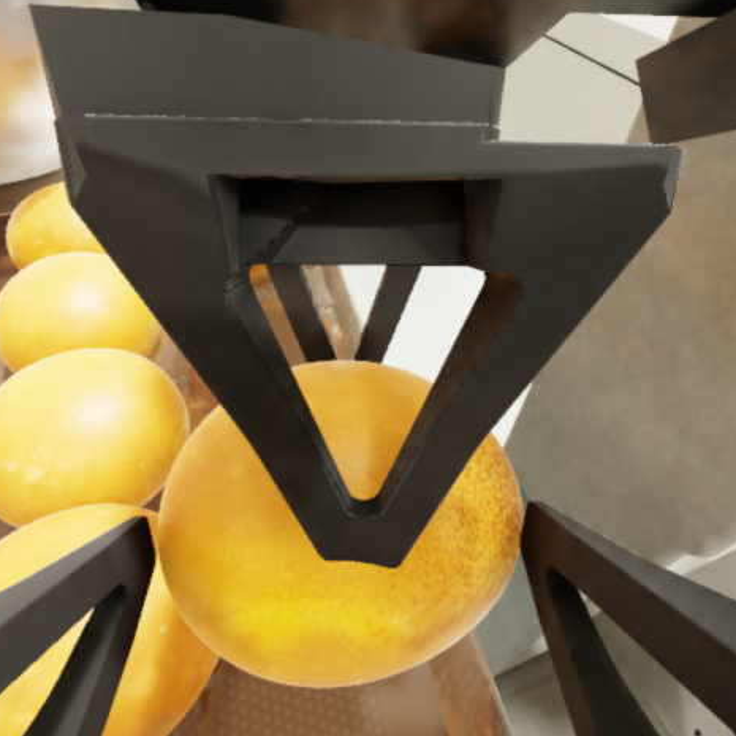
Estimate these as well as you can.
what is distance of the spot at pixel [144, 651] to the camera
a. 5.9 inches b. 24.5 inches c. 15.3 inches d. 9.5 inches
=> a
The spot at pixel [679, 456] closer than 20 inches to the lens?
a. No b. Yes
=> b
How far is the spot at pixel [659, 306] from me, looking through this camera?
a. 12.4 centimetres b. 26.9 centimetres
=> b
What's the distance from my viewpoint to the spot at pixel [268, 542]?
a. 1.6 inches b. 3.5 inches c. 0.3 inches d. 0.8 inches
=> b
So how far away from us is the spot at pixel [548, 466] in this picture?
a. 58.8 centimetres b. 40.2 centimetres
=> b
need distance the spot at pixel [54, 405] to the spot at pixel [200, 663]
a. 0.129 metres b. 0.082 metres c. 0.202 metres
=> a
